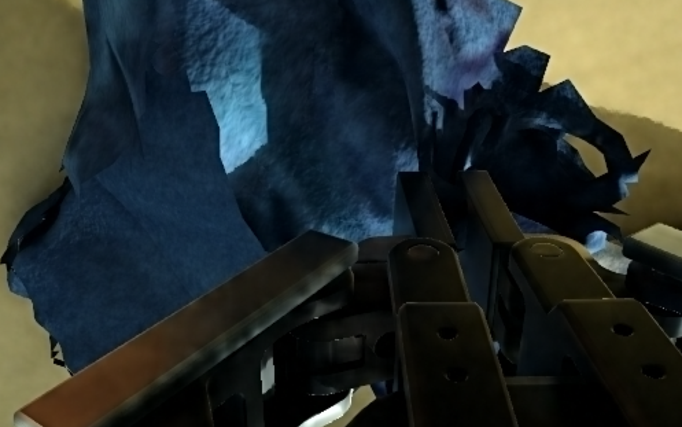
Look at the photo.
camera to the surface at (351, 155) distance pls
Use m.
Roughly 0.202 m.

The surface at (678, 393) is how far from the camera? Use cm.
Roughly 8.9 cm.

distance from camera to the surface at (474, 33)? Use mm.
Roughly 189 mm.

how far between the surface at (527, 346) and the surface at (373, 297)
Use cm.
Roughly 2.6 cm.

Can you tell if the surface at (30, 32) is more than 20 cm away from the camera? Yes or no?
Yes.

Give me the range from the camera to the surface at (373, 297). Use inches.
Roughly 5.0 in.

